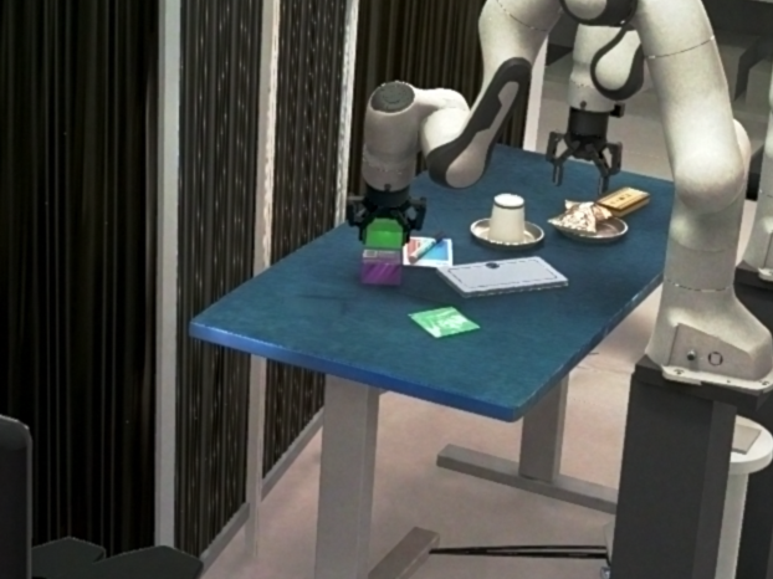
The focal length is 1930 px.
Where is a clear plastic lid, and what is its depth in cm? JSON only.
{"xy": [475, 281], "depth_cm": 335.9}
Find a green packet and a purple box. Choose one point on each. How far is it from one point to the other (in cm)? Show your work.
Green packet: pixel (449, 316), depth ≈ 322.0 cm
Purple box: pixel (374, 261), depth ≈ 333.3 cm
Offset across the image ≈ 15.5 cm
Depth offset = 333.3 - 322.0 = 11.3 cm
Total distance = √(offset across the image² + depth offset²) = √(15.5² + 11.3²) = 19.2 cm
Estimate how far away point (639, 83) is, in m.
3.421
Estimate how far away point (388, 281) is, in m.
3.338
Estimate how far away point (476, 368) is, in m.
3.044
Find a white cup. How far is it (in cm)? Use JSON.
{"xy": [502, 226], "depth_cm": 353.2}
